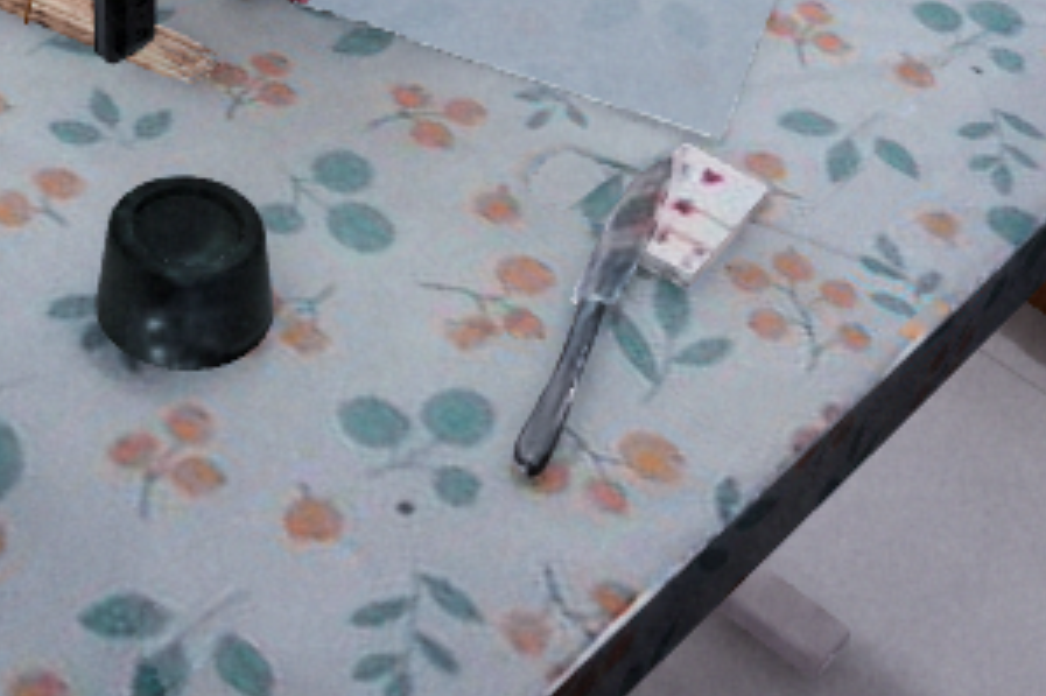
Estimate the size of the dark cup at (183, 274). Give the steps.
Real span ~ 8.5 cm
Opposite edges: (183, 175), (183, 370)
Span in pixels = 370 - 175 = 195 px
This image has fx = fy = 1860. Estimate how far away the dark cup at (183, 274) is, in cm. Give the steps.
Depth = focal length * real span / span in pixels = 1860 * 8.5 / 195 = 81.1 cm
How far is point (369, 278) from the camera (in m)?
0.858
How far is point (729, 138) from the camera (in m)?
0.970
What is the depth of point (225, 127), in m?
0.904
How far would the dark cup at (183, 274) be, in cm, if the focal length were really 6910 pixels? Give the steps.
Depth = focal length * real span / span in pixels = 6910 * 8.5 / 195 = 301.2 cm
